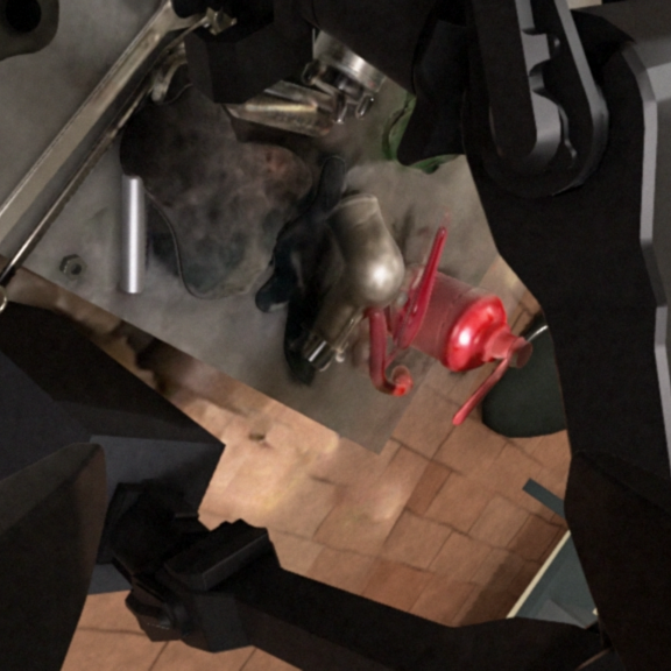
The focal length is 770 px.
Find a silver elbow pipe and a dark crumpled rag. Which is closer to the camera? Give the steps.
Silver elbow pipe: pixel (353, 298), depth ≈ 61.2 cm
Dark crumpled rag: pixel (188, 164), depth ≈ 48.5 cm
Depths: 48.5 < 61.2
Closer: dark crumpled rag
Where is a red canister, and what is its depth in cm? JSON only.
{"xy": [454, 313], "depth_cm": 67.3}
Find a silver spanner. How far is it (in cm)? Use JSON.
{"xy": [1, 230], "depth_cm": 43.6}
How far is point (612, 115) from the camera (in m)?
0.187
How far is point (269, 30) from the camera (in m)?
0.331
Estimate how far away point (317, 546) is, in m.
1.433
